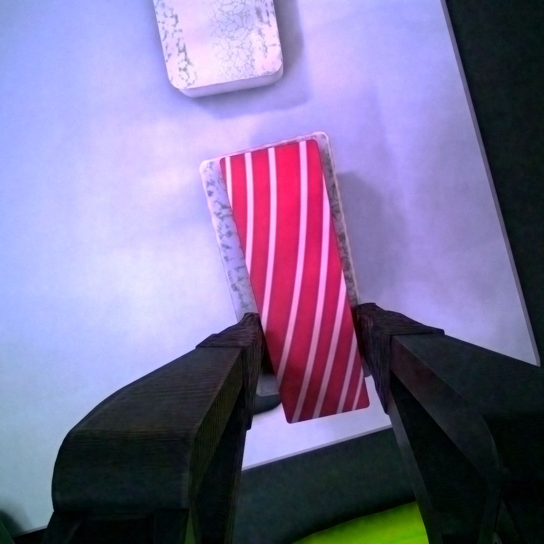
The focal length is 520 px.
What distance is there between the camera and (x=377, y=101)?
0.612 feet

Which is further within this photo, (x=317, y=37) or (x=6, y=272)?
(x=6, y=272)

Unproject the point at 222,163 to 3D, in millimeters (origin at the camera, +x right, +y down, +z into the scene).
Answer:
(-12, -27, 130)

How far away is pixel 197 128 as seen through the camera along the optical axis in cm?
19.0

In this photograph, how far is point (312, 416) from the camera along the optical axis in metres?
0.145

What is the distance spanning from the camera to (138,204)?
0.196m

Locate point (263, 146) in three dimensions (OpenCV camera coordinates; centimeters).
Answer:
(-0.2, -3.4, 14.1)

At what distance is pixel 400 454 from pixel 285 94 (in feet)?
0.509

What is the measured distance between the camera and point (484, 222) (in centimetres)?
19.4

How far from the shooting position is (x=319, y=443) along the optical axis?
0.701 ft

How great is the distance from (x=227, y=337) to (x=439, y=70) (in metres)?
0.126

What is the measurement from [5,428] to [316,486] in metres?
0.134

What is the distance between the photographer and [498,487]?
73 mm

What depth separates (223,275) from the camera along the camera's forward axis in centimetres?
20.1

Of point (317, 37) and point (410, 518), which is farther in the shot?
point (410, 518)

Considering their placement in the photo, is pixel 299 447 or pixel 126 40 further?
pixel 299 447

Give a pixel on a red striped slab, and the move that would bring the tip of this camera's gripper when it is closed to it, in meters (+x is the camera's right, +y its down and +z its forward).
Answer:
(304, 265), offset (-0.002, -0.016, -0.015)

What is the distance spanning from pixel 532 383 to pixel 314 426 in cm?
13.7
